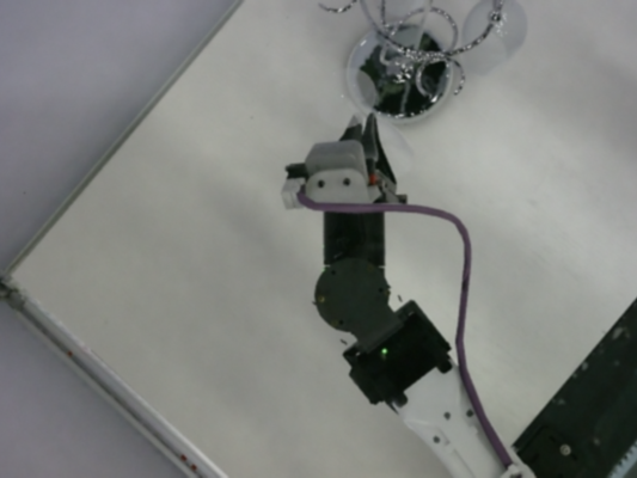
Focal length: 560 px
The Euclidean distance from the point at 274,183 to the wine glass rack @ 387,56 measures 0.243 metres.
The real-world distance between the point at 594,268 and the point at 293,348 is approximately 0.433 metres.
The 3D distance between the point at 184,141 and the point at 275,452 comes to 0.469 metres.
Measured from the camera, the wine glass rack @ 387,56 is 0.798 metres away.
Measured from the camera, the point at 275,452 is 0.784 metres away.
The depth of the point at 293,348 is 0.795 metres.
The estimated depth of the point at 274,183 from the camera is 0.817 metres.
